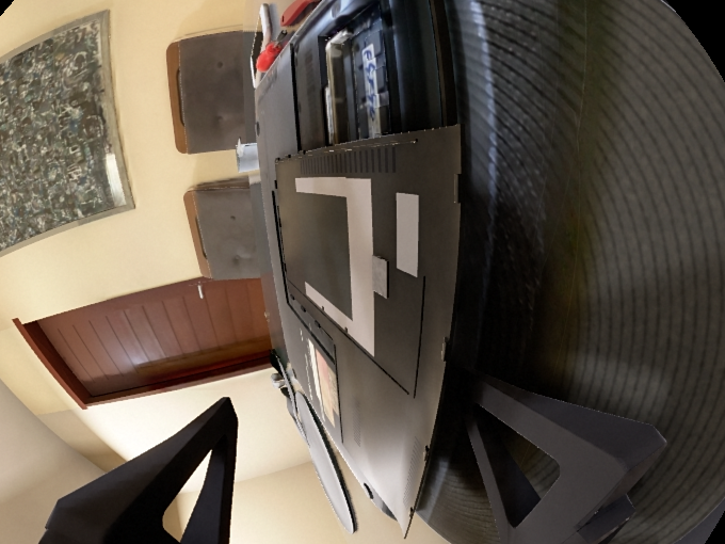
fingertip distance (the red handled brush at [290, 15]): 12.7 inches
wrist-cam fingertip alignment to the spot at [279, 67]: Left: 1.4 inches and up: 6.1 inches
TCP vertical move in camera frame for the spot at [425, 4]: Up
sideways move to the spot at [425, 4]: Right: 1.1 inches
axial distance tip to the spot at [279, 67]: 5.2 inches
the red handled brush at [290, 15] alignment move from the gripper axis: Left: 1.4 inches and up: 9.5 inches
